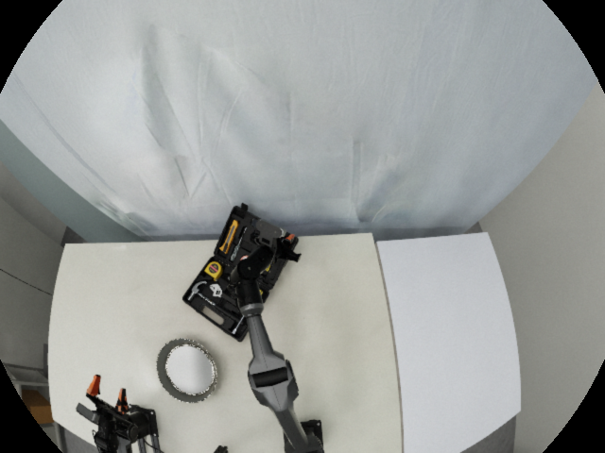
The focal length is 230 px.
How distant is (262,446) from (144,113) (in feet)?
3.457

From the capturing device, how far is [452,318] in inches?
28.69

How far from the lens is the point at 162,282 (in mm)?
758

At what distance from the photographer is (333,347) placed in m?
0.691

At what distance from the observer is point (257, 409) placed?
0.570 m

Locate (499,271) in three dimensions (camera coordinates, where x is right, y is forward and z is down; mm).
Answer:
(999, 833, 228)

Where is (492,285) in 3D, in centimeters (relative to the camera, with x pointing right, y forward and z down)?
(90.6, 79.7, 28.2)

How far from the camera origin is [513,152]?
584mm

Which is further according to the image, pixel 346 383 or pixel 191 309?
pixel 191 309

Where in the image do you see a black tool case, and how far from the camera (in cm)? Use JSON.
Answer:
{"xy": [240, 217], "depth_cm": 78.9}

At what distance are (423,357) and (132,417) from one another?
104.6cm

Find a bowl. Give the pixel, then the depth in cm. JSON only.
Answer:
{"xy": [183, 383], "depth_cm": 58.2}

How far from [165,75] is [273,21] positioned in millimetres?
254

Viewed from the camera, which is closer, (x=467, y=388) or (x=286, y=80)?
(x=286, y=80)

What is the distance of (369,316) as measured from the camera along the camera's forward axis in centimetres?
74.8

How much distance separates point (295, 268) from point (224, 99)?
0.607 metres

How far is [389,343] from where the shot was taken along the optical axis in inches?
27.56

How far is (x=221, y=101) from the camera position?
17.41 inches

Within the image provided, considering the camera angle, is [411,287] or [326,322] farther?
[411,287]
